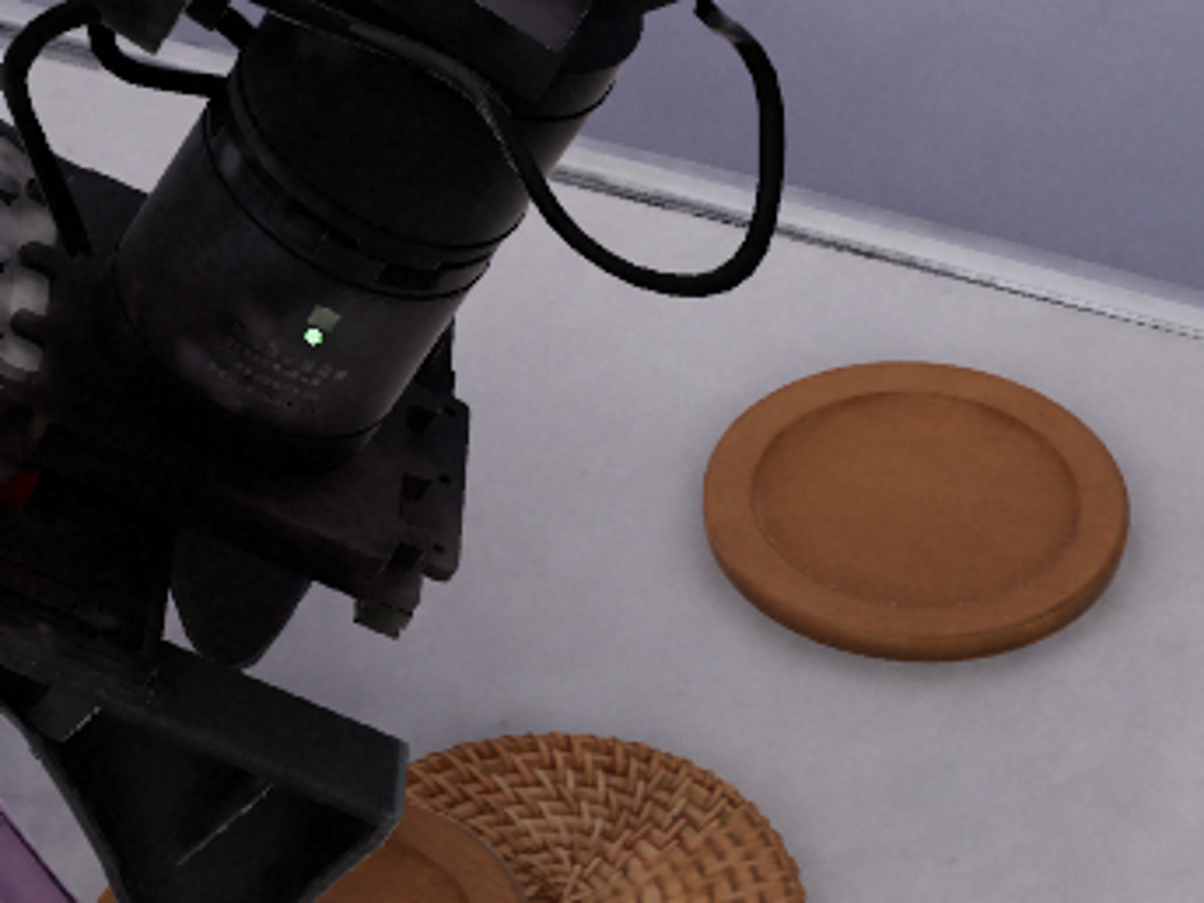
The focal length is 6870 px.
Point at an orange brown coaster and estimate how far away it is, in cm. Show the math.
Position in the image: (820, 470)
Edge pixels: (700, 511), (1130, 511)
Apparent span = 1130 - 700 = 430 px
Real span: about 9.2 cm
Depth = focal length * real span / apparent span = 6870 * 9.2 / 430 = 147.0 cm
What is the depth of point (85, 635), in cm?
119.9
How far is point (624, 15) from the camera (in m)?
1.143
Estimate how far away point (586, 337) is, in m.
1.507
